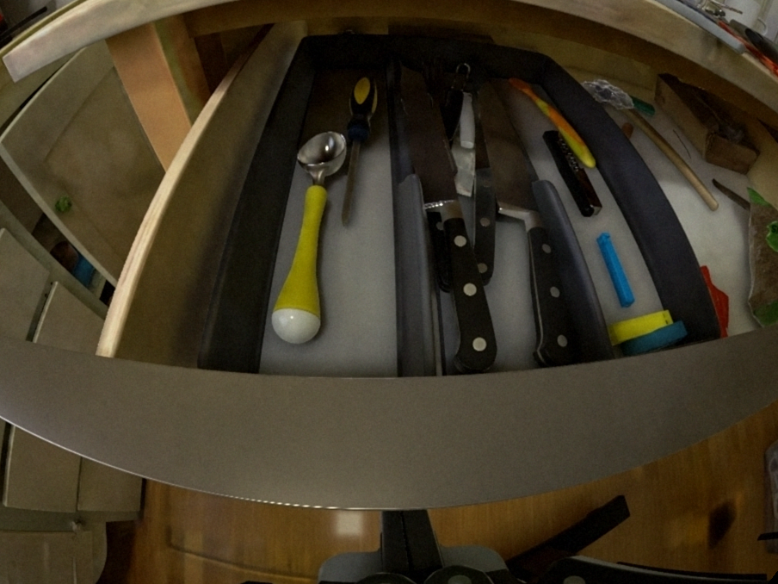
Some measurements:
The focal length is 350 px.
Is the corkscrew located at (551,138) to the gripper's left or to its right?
right

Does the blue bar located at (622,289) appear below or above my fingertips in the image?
above

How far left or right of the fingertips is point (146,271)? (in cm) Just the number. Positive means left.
10.8

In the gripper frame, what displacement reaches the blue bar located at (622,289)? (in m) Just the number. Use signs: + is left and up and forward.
-0.176, 0.064, 0.122

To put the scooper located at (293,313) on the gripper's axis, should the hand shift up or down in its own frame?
up

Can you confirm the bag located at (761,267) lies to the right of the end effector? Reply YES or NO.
YES

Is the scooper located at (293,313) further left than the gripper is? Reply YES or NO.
YES

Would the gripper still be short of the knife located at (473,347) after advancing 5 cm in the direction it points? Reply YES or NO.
YES

